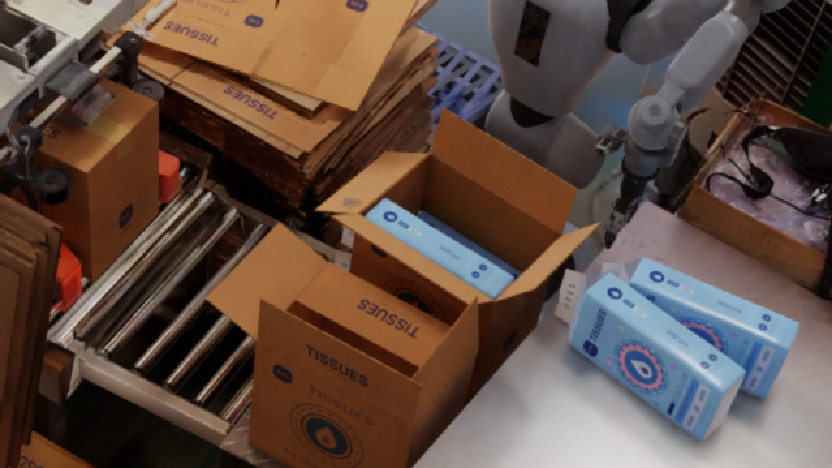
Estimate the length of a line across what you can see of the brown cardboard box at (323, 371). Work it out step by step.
Physical size ≈ 42.2 cm
Edges: (275, 458), (372, 285)
Size in pixels = √((372 - 275)² + (458 - 285)²) = 198 px
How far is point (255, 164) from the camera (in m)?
3.570
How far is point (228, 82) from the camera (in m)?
3.567
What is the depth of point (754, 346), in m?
2.997
